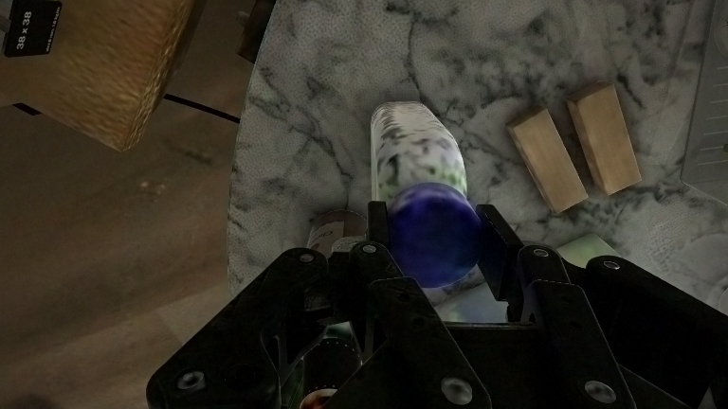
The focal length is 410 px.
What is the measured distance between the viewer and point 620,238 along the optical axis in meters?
0.32

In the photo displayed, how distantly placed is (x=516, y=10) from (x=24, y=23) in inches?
11.90

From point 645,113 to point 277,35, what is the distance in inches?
9.98

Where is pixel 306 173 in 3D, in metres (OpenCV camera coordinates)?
(-0.041, -0.022, 0.298)

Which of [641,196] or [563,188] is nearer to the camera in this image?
[563,188]

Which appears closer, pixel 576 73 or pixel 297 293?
pixel 297 293

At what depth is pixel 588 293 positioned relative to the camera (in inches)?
4.63

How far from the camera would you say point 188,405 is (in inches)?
2.81

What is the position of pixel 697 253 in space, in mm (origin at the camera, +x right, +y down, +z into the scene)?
(266, 39, 328)

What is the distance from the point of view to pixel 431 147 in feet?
0.56

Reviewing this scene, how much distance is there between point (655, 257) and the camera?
0.33m

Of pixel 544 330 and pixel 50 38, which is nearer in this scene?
pixel 544 330

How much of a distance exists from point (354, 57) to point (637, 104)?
0.20 metres

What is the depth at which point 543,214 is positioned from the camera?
0.31 metres

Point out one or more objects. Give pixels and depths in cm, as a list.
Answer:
- wooden block [559,180]: 28.5 cm

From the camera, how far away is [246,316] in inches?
3.64

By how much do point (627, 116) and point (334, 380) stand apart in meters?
0.26

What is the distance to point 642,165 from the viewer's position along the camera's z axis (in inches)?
11.75
